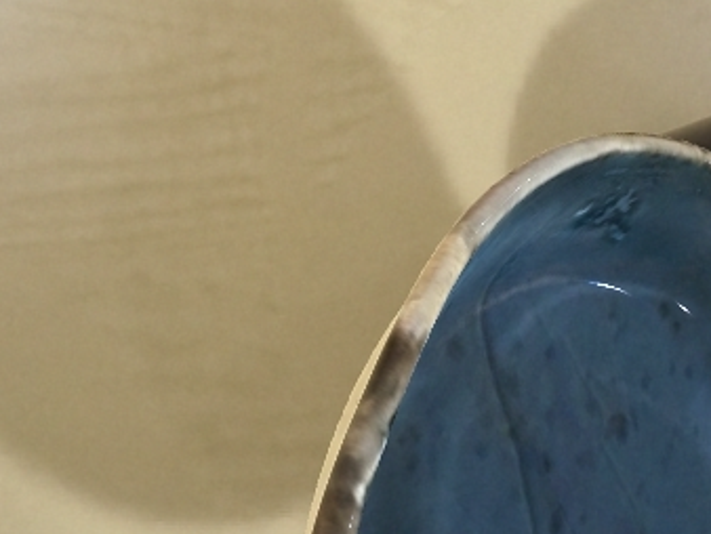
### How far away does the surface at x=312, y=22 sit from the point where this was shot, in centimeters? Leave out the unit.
38.0

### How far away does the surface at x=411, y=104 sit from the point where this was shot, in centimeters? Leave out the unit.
39.6

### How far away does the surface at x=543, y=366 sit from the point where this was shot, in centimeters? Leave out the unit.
20.7

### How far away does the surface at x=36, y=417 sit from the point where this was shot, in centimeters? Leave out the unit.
31.0

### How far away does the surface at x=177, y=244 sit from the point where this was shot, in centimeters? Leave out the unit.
34.1

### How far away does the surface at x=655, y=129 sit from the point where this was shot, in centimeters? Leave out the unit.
45.9

